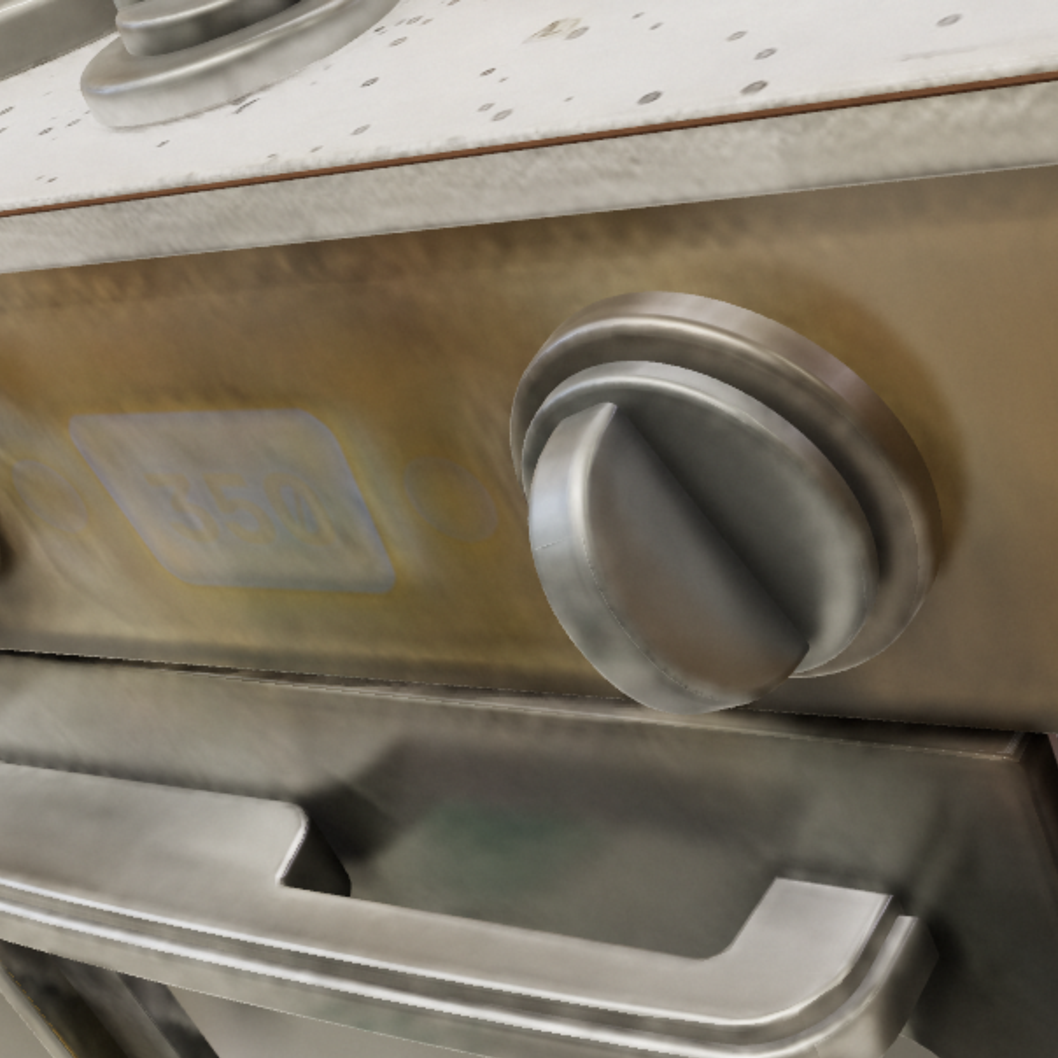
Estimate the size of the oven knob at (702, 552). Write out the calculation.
Physical size ≈ 4.6 cm
Opposite edges: (601, 364), (776, 688)
Size in the image = √((776 − 601)² + (688 − 364)²) = 368 px
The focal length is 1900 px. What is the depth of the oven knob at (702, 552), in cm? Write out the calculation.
Depth = focal length × physical size / size in the image = 1900 × 4.6 / 368 = 23.8 cm
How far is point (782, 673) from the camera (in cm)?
23.9
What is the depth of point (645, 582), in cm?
22.8
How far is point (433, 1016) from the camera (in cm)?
30.9
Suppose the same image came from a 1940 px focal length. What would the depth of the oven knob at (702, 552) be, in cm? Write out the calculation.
Depth = focal length × physical size / size in the image = 1940 × 4.6 / 368 = 24.2 cm
